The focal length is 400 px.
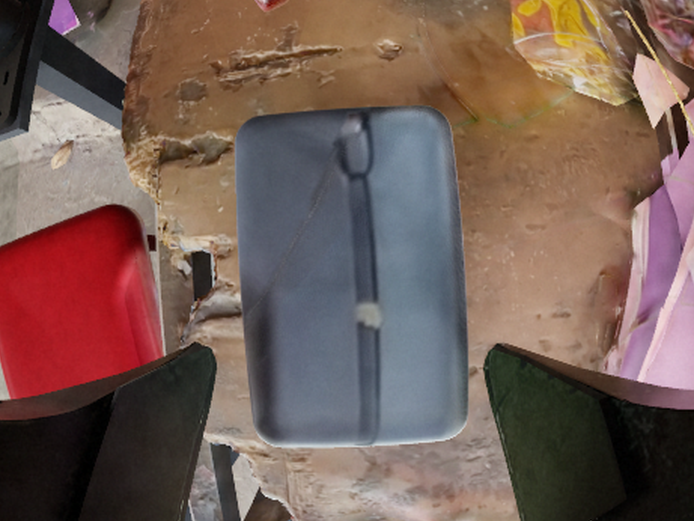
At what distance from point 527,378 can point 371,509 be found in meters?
0.196

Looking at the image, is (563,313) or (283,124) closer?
(283,124)

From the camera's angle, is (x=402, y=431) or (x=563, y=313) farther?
(x=563, y=313)

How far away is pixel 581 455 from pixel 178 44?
11.97 inches

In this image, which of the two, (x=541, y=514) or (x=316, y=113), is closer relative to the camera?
(x=541, y=514)

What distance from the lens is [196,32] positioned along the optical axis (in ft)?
0.775

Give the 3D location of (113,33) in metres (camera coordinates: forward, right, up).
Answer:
(0.853, -0.636, 0.621)

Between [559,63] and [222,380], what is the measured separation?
0.301 m

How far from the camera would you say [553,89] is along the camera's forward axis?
227 mm

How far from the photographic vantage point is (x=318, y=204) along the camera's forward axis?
0.408 ft

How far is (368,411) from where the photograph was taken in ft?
0.404

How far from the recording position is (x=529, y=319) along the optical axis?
0.227 meters

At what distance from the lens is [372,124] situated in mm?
125

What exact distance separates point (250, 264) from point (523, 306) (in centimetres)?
17.3

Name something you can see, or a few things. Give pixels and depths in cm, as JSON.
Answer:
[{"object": "small blue-grey case", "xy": [312, 297], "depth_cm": 12.4}, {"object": "yellow snack wrapper", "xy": [556, 33], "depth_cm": 22.1}, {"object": "pink sheet", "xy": [639, 241], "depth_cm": 22.2}]

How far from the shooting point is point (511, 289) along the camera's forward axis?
228 mm

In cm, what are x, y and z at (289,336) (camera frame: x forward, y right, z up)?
(12.4, -1.8, -2.4)

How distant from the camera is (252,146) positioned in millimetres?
126
